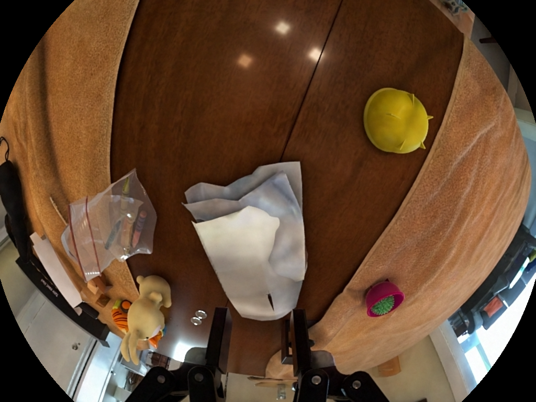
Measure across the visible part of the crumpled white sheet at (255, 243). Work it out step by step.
Physical size ≈ 9.2 cm
Endpoints: (204, 249), (304, 238)
Size in pixels = sqrt((304 - 204)^2 + (249 - 238)^2) = 101 px
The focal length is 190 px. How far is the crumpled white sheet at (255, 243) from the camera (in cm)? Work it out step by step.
Depth = focal length * physical size / size in pixels = 190 * 9.2 / 101 = 17.3 cm
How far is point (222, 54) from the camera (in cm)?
11.9
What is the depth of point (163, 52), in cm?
11.3
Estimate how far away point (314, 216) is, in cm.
18.5
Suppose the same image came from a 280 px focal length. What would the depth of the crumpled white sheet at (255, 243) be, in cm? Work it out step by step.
Depth = focal length * physical size / size in pixels = 280 * 9.2 / 101 = 25.5 cm
